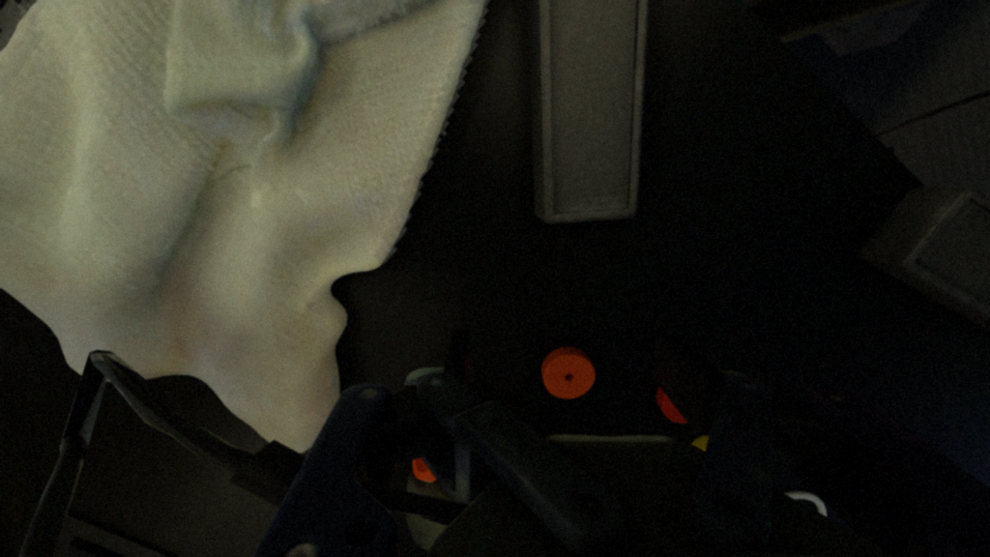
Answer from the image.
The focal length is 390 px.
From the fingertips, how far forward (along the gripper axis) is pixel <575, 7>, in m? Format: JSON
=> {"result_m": 0.043}
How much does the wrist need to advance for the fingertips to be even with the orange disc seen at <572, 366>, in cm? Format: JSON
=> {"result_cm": 6.7}
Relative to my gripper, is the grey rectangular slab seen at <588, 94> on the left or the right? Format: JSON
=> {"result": "right"}
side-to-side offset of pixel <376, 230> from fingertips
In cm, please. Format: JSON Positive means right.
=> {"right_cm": -9.2}
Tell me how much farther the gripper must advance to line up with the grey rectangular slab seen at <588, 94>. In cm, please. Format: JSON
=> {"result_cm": 4.4}
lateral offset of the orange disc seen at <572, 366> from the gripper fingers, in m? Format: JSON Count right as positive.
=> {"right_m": 0.022}
